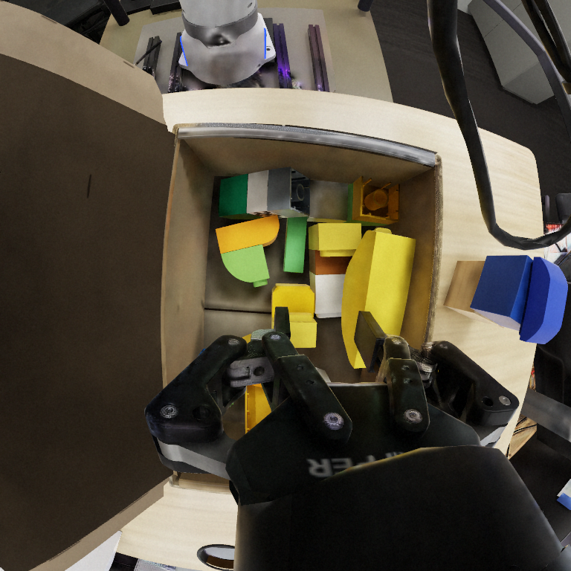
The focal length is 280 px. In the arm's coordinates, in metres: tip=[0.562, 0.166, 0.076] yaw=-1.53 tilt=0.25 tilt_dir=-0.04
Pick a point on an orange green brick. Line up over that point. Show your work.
Orange green brick: pixel (242, 239)
Where the gripper would land: (311, 310)
Offset right in the image ~ -0.056 m
Offset up in the image ~ 0.051 m
Image right, in the arm's axes = (cos(yaw), sin(yaw)) = (cos(-1.53), sin(-1.53)) = (0.041, -0.999)
Image up, in the arm's axes = (-sin(yaw), cos(yaw)) = (0.999, 0.041)
Move = offset right * image right + offset up * image up = -0.056 * (0.041, -0.999) + 0.051 * (0.999, 0.041) = (0.049, 0.058) m
Goal = tip + move = (0.562, 0.166) + (0.049, 0.058) = (0.611, 0.224) m
Distance to move = sqrt(0.049**2 + 0.058**2) = 0.076 m
Lined up before moving (within 0.02 m)? 0.076 >= 0.02, so no
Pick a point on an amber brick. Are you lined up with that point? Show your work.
Amber brick: pixel (369, 205)
Where the gripper would land: (311, 310)
Offset right in the image ~ 0.038 m
Offset up in the image ~ 0.085 m
Image right, in the arm's axes = (cos(yaw), sin(yaw)) = (cos(-1.53), sin(-1.53)) = (0.041, -0.999)
Image up, in the arm's axes = (-sin(yaw), cos(yaw)) = (0.999, 0.041)
Move = offset right * image right + offset up * image up = 0.038 * (0.041, -0.999) + 0.085 * (0.999, 0.041) = (0.086, -0.034) m
Goal = tip + move = (0.562, 0.166) + (0.086, -0.034) = (0.648, 0.132) m
Distance to move = sqrt(0.086**2 + (-0.034)**2) = 0.092 m
Lined up (within 0.02 m)? 0.092 >= 0.02, so no
